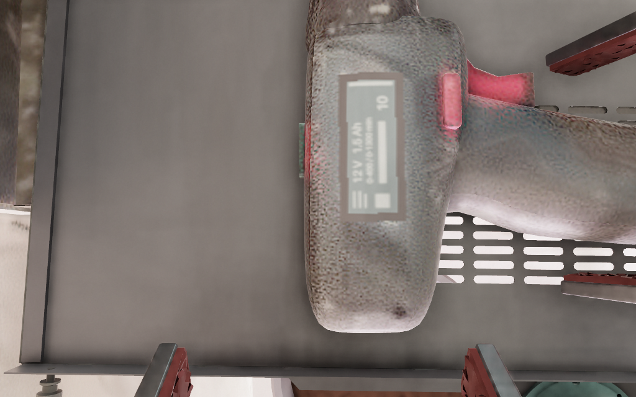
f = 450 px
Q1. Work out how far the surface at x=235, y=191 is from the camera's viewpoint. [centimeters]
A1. 21.9

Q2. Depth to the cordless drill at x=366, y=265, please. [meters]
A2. 0.162

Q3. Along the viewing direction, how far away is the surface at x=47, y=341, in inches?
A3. 8.3

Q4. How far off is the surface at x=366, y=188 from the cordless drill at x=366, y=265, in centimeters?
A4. 2.8

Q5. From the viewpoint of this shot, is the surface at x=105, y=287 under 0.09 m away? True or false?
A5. False.

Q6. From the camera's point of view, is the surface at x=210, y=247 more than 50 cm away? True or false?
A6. False.

